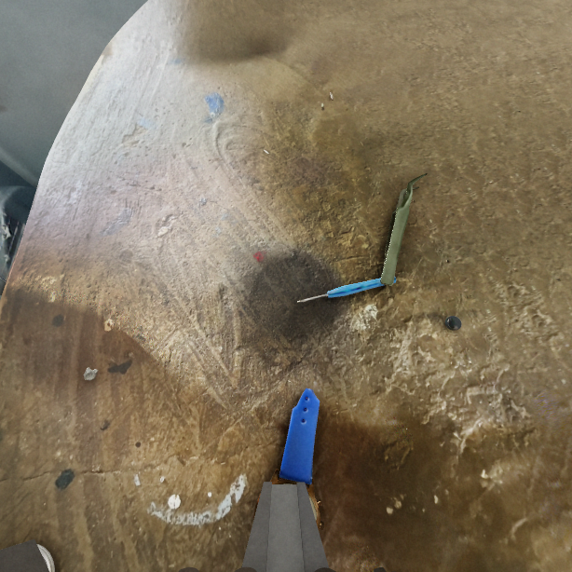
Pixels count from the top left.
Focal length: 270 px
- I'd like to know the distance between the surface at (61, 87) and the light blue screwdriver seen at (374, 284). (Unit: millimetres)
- 1286mm
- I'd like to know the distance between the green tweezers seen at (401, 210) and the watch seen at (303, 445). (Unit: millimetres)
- 193mm
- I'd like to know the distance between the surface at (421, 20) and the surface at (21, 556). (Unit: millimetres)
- 597mm
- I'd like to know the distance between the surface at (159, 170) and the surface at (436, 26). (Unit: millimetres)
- 386mm
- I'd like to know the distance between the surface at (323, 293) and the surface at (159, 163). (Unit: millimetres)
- 208mm
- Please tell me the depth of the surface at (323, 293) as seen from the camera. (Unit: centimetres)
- Estimated at 21.1cm.
